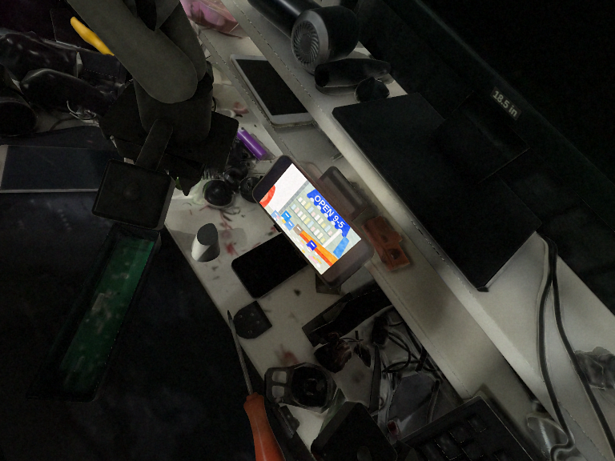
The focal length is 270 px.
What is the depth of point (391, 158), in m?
0.27
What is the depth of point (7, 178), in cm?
32.2
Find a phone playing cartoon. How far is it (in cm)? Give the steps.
Position in the image: (314, 235)
Endpoints: (265, 173), (355, 271)
Span in pixels = √((355 − 265)² + (271 − 173)²) = 133 px
Actual span ≈ 16.6 cm
Distance = focal length × actual span ÷ span in pixels = 270 × 16.6 ÷ 133 = 33.7 cm
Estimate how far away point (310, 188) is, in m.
0.32
